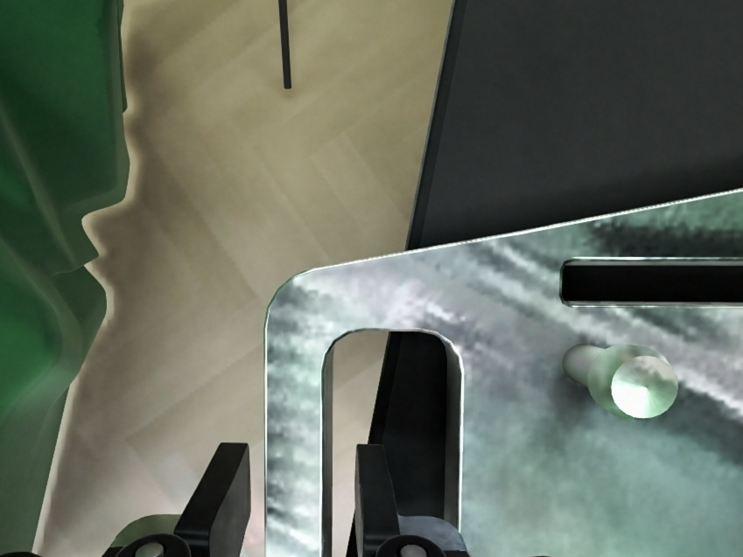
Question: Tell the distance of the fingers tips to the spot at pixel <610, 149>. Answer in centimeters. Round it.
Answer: Roughly 11 centimeters.

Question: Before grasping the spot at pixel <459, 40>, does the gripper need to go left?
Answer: Nope.

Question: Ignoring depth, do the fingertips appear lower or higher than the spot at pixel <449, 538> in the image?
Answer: Higher.

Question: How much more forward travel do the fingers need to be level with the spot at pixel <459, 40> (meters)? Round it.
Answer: 0.02 meters forward.

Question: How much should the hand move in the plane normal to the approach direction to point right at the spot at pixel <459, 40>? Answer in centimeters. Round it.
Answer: 4 centimeters right; 11 centimeters up.

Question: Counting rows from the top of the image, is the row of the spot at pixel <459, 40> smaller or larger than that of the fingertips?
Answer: Smaller.

